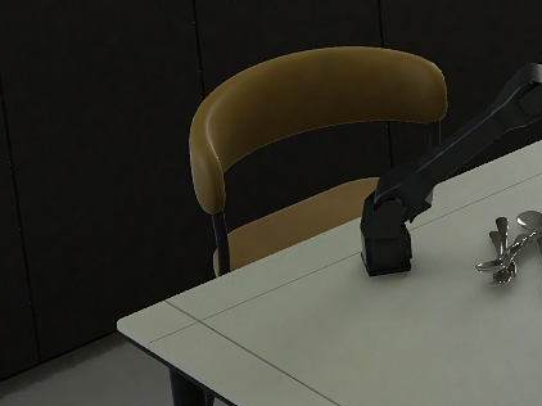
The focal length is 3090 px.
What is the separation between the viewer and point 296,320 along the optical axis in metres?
4.37

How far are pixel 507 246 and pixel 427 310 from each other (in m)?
0.21

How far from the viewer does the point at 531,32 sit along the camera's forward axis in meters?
6.26

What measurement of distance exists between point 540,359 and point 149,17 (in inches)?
65.16

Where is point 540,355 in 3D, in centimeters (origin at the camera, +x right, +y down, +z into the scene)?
(36.8, 20.8, 422.6)

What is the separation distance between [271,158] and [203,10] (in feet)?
1.21

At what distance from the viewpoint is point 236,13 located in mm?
5783

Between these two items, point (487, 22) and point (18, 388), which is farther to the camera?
point (487, 22)

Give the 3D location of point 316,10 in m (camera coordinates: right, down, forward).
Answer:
(0.087, -0.366, 5.899)

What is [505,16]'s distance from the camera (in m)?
6.21

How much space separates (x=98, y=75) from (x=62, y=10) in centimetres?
15.7

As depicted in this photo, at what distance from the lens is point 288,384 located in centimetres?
421.6

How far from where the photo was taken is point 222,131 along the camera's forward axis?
5.18m

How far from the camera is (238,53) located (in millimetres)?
5816

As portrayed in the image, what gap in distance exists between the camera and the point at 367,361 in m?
4.25
